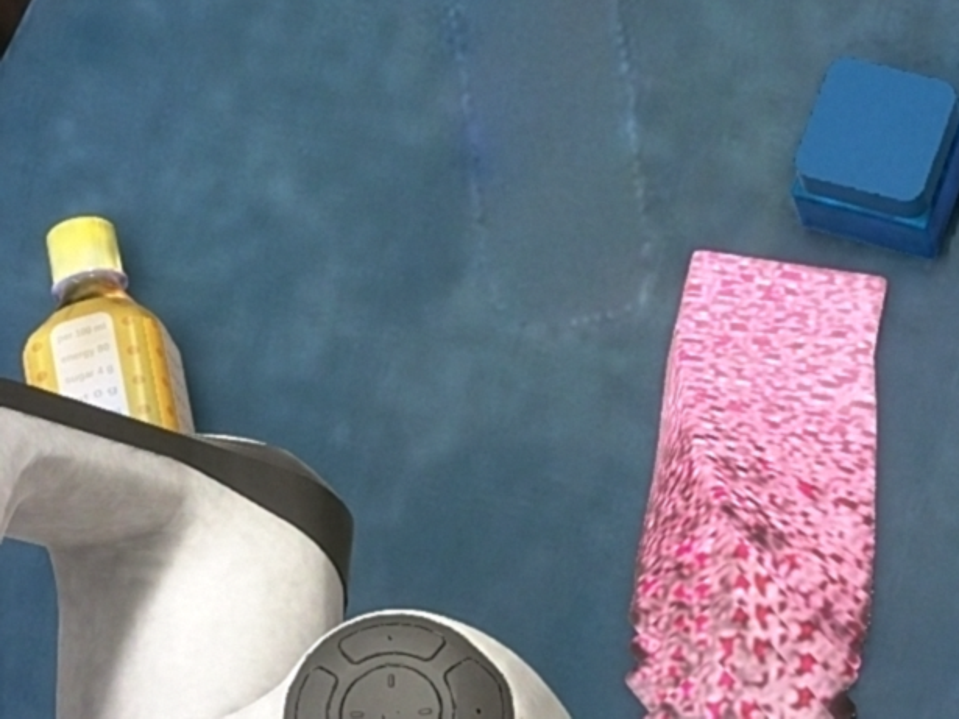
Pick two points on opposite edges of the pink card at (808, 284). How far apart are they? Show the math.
Real size ≈ 8.6 cm
Edge pixels: (689, 272), (885, 293)
Size in the image = √((885 - 689)² + (293 - 272)²) = 197 px
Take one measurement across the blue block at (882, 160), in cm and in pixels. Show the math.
Real size ≈ 7.7 cm
Edge pixels: (861, 241), (906, 72)
Size in the image = √((906 - 861)² + (241 - 72)²) = 175 px
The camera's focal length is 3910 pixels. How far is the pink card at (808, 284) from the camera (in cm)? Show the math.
Depth = focal length · real size / size in the image = 3910 · 8.6 / 197 = 170.7 cm
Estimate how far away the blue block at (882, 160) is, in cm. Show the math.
Depth = focal length · real size / size in the image = 3910 · 7.7 / 175 = 172.0 cm
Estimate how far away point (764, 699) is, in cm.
160.5
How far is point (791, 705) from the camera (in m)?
1.602
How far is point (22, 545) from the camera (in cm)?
168.3
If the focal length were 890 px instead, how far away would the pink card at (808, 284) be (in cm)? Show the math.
Depth = focal length · real size / size in the image = 890 · 8.6 / 197 = 38.9 cm
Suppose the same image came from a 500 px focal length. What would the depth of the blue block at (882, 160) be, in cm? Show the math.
Depth = focal length · real size / size in the image = 500 · 7.7 / 175 = 22.0 cm
